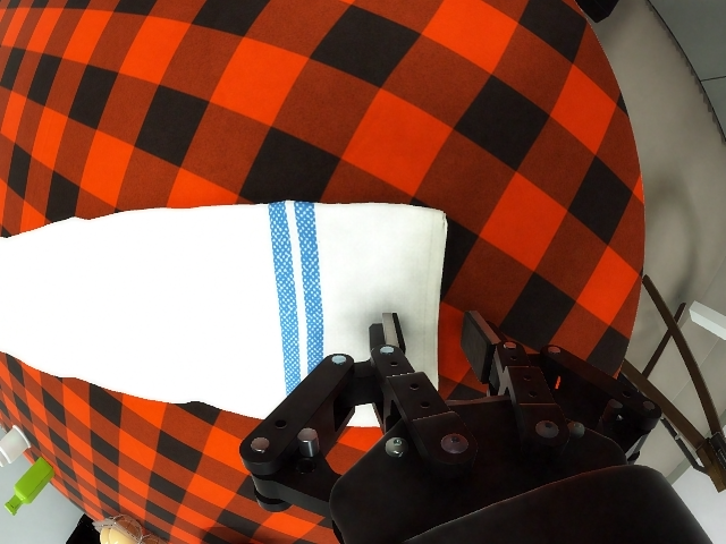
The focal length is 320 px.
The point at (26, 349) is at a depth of 7.5 in.
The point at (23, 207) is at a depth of 6.1 in.
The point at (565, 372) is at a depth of 4.0 in.
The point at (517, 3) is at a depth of 4.7 in.
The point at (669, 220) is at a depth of 34.1 in.
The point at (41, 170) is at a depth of 5.8 in.
